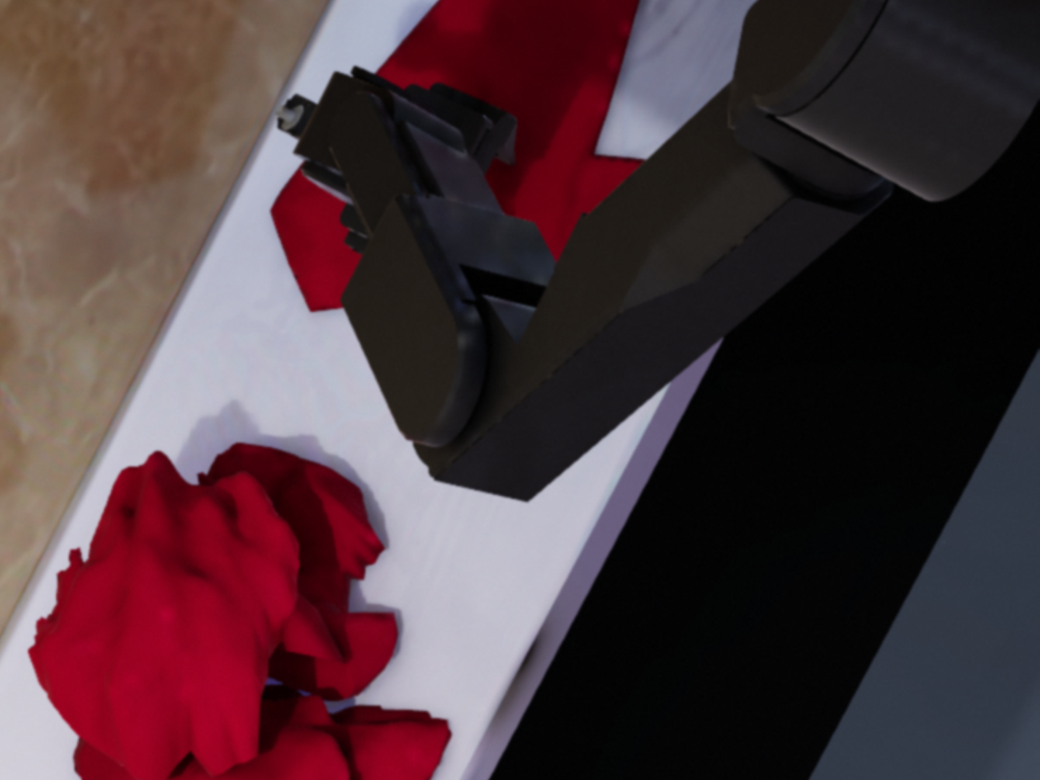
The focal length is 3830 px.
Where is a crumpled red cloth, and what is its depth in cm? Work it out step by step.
Location: (201, 602)
Opposite edges: (125, 768), (198, 485)
Apparent size = sqrt((198 - 125)**2 + (768 - 485)**2) = 292 px
Real size ~ 19.6 cm
Distance from the camera = focal length * real size / apparent size = 3830 * 19.6 / 292 = 257.1 cm
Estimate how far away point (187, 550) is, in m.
2.49
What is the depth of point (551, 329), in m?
2.03
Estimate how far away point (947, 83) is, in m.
1.79
